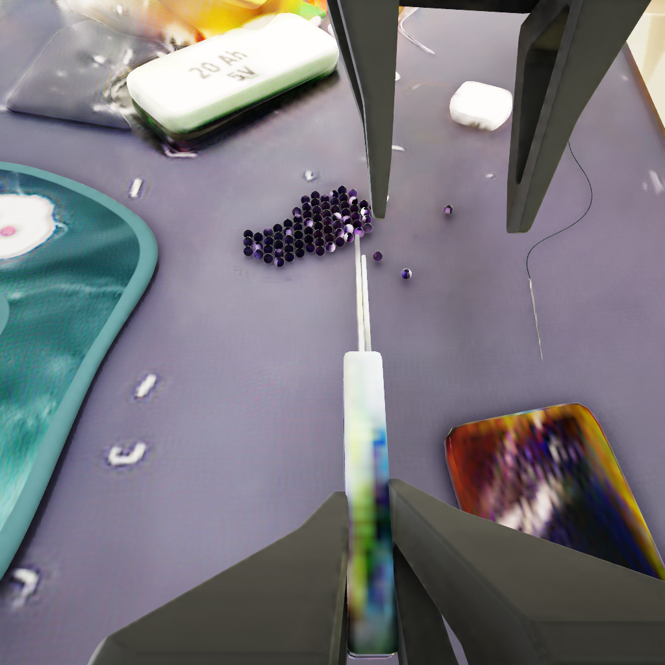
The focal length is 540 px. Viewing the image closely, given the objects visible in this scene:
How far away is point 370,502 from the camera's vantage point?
0.353 feet

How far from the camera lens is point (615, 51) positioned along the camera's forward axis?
0.450 feet

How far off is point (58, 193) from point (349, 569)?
0.317m

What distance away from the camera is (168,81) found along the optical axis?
37.9 centimetres

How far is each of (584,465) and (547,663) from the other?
0.221m

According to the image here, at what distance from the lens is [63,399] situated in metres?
0.249

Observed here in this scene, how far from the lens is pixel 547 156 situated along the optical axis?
151 mm

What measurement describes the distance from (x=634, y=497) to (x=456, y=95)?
11.85 inches

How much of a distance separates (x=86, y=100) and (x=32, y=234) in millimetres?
145

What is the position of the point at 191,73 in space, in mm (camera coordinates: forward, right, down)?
(385, -100, -184)

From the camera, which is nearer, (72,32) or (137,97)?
(137,97)

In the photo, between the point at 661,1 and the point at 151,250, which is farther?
the point at 661,1

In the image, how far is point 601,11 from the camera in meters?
0.133

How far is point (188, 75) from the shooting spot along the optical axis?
0.384 m

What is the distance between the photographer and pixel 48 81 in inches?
16.31

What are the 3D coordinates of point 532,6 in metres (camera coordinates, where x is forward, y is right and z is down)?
(0.182, 0.067, -0.109)

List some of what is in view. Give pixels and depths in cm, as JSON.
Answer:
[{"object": "pale rounded rectangular block", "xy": [173, 95], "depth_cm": 36.9}]

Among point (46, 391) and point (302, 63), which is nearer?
point (46, 391)
